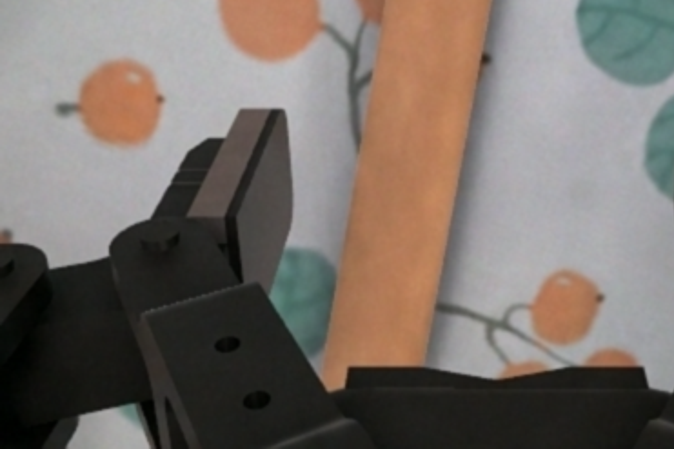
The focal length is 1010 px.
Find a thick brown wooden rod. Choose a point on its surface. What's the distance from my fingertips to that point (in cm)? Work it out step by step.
Where the fingertips would meet: at (484, 160), depth ≈ 16.9 cm
Thick brown wooden rod: at (371, 324), depth ≈ 25.9 cm
Ahead = object depth − fingertip depth = 25.9 − 16.9 = 9.0 cm
Right of the fingertips ≈ -2.7 cm
Down from the fingertips ≈ 4.8 cm
Straight-line distance = √(ahead² + right² + down²) = √(9.0² + (-2.7)² + 4.8²) = 10.6 cm
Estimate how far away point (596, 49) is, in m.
0.279
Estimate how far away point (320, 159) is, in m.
0.281
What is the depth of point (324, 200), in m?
0.283
